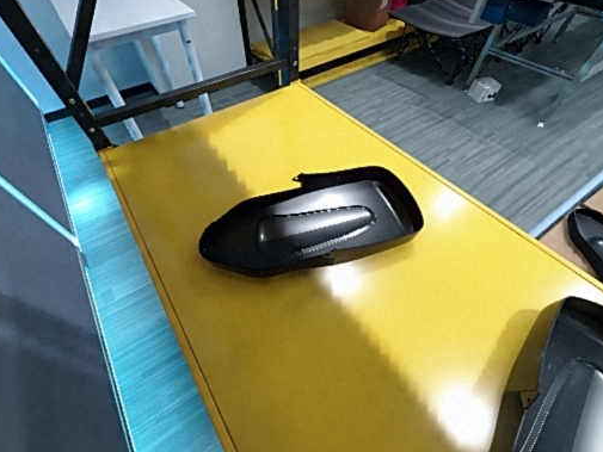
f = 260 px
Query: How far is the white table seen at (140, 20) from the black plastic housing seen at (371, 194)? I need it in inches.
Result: I'd say 49.0 inches.
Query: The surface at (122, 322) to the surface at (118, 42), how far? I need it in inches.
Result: Somewhere around 45.6 inches.
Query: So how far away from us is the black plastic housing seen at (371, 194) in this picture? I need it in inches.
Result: I'd say 17.8 inches.
